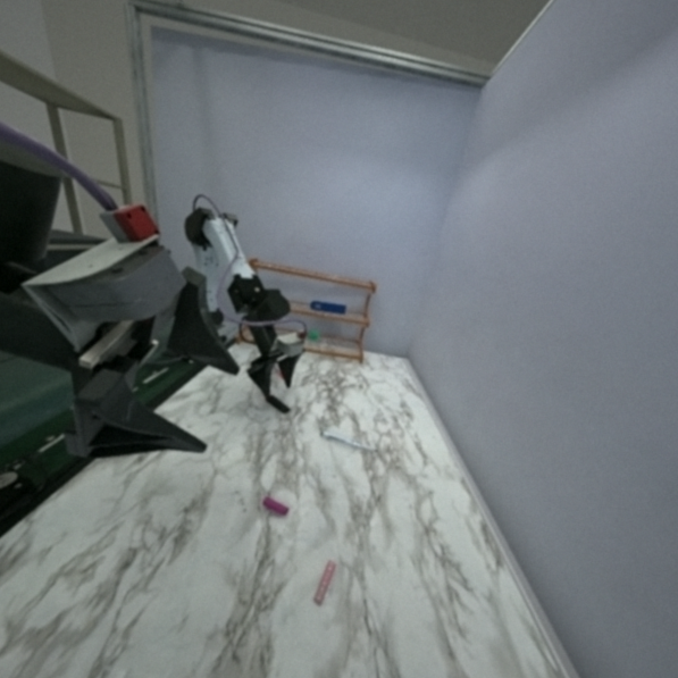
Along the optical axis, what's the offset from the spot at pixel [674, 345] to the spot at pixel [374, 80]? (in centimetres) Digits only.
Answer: 56.7
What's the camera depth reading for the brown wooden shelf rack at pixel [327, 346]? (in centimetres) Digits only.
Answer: 96.2
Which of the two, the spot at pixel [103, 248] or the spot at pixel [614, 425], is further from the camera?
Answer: spot at pixel [614, 425]
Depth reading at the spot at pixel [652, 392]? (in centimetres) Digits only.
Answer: 25.0
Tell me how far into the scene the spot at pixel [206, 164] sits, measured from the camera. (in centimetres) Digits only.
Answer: 92.3
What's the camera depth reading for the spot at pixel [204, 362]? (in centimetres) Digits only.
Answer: 26.8
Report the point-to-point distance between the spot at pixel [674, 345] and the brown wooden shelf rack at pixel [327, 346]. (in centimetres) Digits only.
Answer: 82.7
